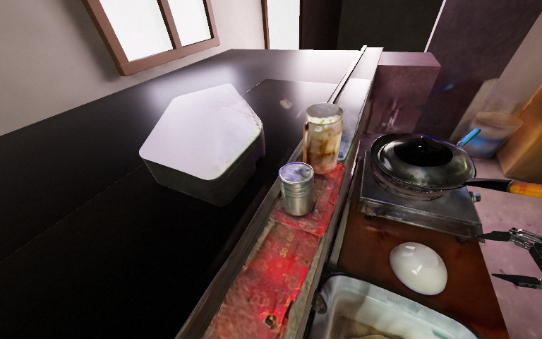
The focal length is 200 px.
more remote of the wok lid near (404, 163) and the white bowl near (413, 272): The wok lid
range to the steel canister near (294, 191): 29.4cm
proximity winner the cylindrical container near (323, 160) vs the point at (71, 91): The cylindrical container near (323, 160)
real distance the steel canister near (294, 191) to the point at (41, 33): 109.7cm
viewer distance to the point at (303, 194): 29.9cm
